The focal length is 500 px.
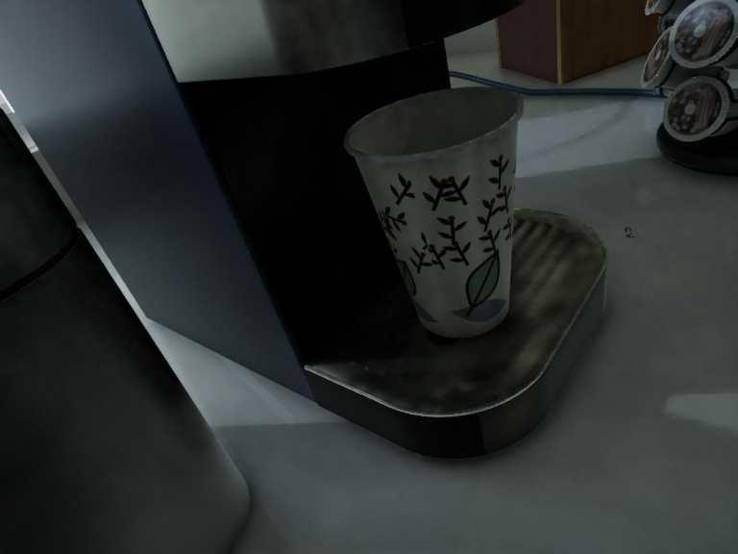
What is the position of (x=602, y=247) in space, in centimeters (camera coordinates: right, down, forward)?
(14.9, -1.9, 31.9)

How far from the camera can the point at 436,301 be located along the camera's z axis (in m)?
0.266

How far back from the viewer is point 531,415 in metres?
0.259

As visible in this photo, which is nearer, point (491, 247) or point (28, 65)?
point (491, 247)

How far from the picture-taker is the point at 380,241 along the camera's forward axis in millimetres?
328

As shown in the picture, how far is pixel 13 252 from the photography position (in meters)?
0.159

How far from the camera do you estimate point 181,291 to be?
1.155 feet

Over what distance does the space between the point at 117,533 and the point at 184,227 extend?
155 millimetres

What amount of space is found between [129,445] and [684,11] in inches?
18.50

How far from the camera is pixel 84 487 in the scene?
0.619 ft

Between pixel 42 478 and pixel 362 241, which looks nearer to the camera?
pixel 42 478

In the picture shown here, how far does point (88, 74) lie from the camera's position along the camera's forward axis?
247 mm

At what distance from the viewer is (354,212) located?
0.303 meters

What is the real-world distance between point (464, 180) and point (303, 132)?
0.306 feet

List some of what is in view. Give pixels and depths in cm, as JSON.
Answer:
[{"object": "blue cable", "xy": [620, 92], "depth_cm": 60.6}, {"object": "white patterned paper cup", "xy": [446, 224], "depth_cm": 22.9}]

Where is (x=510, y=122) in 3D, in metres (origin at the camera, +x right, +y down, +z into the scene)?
(0.059, -0.065, 0.210)

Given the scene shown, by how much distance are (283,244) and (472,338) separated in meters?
0.116

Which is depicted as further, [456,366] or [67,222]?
[456,366]
